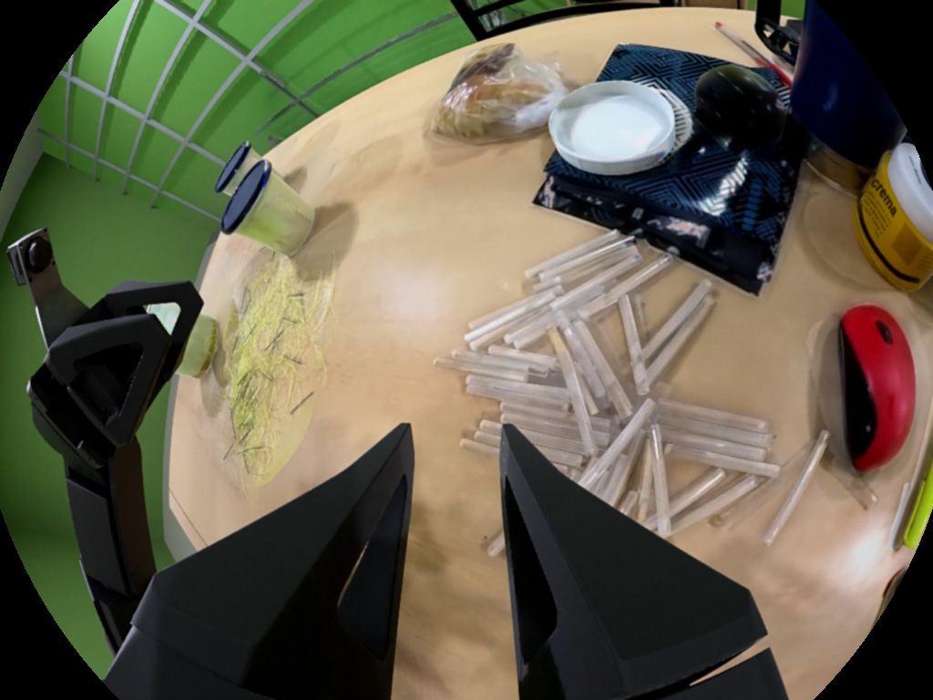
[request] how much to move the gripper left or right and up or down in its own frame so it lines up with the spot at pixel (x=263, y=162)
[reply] 0.243 m to the left and 0.127 m up
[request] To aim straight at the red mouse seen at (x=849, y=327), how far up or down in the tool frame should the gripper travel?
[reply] 0.033 m up
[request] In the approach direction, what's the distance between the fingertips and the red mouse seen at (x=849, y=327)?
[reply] about 0.020 m
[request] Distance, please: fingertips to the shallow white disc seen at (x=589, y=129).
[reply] about 0.256 m
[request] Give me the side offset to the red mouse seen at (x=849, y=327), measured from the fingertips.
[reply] 0.211 m to the right
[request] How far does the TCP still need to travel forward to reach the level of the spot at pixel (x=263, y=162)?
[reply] about 0.312 m
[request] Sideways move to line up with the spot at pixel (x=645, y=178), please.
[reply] 0.128 m to the right
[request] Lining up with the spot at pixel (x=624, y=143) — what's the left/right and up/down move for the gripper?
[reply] 0.120 m to the right and 0.113 m up
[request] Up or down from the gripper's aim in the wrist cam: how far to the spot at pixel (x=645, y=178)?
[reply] 0.087 m up
